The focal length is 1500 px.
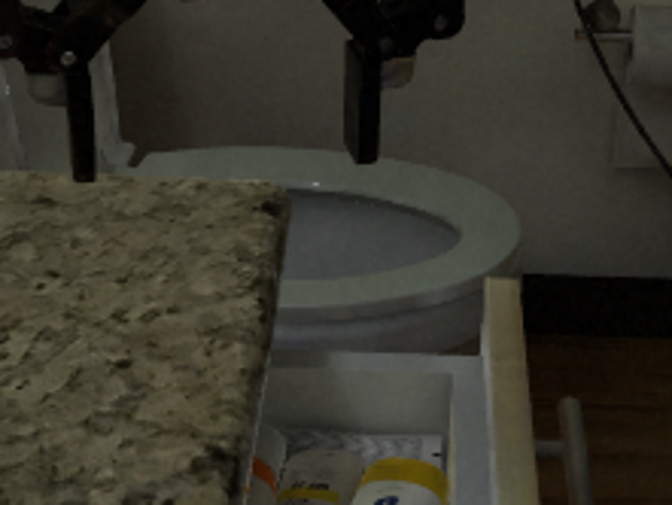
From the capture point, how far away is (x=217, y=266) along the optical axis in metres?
0.715

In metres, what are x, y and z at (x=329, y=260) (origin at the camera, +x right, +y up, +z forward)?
(-0.007, -0.009, 1.760)

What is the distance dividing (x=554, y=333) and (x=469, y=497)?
1504 mm

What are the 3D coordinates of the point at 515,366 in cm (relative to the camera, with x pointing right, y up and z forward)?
(8.6, -5.5, 71.5)

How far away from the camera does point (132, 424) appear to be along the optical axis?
1.996 ft

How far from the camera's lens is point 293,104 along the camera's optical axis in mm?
2010

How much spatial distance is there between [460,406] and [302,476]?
8.6 cm

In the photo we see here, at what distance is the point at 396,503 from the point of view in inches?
27.49

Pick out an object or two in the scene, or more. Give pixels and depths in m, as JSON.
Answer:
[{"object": "toilet seat", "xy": [491, 217], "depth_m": 1.594}]

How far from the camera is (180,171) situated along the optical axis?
1677 millimetres

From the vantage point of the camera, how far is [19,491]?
22.53 inches

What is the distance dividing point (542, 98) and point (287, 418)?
1272mm

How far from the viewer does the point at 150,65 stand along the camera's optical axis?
199.3cm

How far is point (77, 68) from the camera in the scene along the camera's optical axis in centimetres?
45.7
